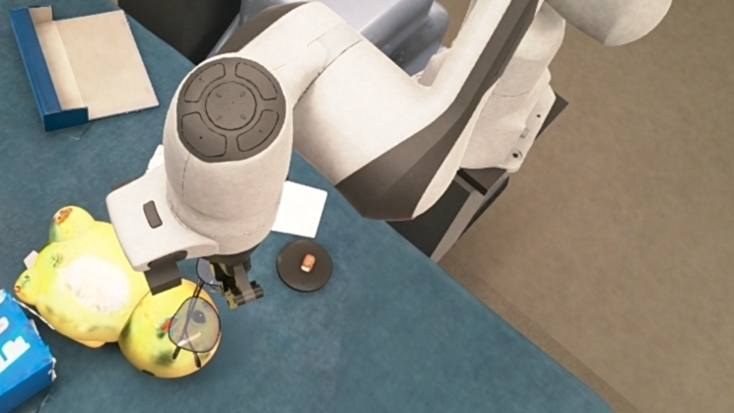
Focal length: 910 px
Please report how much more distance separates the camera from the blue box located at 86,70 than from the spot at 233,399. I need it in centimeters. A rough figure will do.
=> The blue box located at 86,70 sits deeper in the scene than the spot at 233,399, by 16 centimeters.
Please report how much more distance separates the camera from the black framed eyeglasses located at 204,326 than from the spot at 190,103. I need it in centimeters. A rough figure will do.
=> The black framed eyeglasses located at 204,326 sits deeper in the scene than the spot at 190,103, by 28 centimeters.
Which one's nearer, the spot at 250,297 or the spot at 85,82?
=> Between the spot at 250,297 and the spot at 85,82, the one that comes first in depth is the spot at 250,297.
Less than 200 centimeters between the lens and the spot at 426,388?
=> Yes
